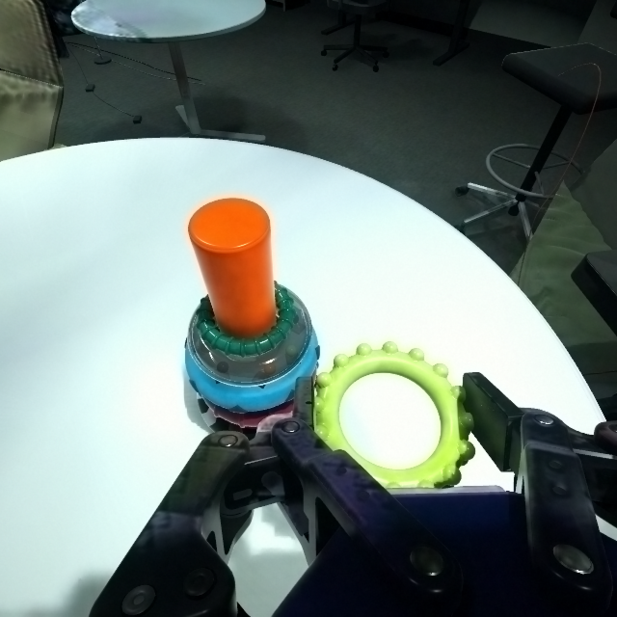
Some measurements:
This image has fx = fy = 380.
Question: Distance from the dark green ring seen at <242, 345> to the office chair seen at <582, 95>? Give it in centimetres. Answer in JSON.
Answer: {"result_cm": 172.0}

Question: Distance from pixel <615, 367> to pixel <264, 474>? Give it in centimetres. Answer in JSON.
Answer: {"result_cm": 125.3}

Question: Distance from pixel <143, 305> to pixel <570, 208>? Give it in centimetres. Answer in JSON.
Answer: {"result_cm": 165.4}

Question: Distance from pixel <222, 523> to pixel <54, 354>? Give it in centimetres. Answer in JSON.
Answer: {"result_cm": 33.1}

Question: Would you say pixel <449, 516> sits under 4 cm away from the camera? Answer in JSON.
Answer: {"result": false}

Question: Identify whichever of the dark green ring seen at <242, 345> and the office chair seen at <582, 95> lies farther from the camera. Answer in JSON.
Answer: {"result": "office chair"}

